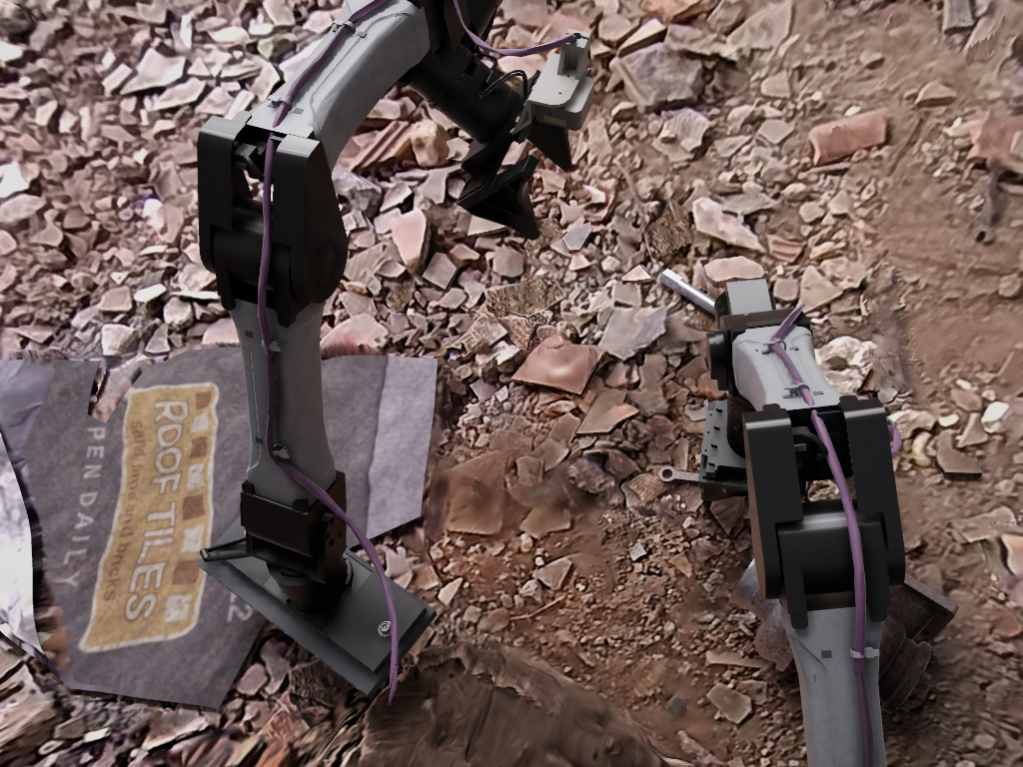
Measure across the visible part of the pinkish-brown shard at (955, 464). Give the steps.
Actual span ~ 4.6 cm
Endpoints: (936, 457), (981, 474)
Apparent span = sqrt((981 - 936)**2 + (474 - 457)**2) = 48 px
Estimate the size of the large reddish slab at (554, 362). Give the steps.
Actual span ~ 7.9 cm
Endpoints: (528, 357), (595, 372)
Apparent span = sqrt((595 - 528)**2 + (372 - 357)**2) = 69 px
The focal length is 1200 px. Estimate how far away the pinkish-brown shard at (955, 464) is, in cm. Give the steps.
Distance = focal length * actual span / apparent span = 1200 * 4.6 / 48 = 115.0 cm
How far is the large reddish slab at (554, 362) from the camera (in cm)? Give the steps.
Distance = focal length * actual span / apparent span = 1200 * 7.9 / 69 = 137.4 cm
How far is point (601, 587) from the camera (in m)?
1.214
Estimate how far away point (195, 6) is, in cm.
172.3
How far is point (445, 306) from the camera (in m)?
1.395
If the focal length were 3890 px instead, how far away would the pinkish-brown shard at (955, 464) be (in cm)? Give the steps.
Distance = focal length * actual span / apparent span = 3890 * 4.6 / 48 = 372.8 cm
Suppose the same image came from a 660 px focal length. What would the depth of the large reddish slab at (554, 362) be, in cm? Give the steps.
Distance = focal length * actual span / apparent span = 660 * 7.9 / 69 = 75.6 cm
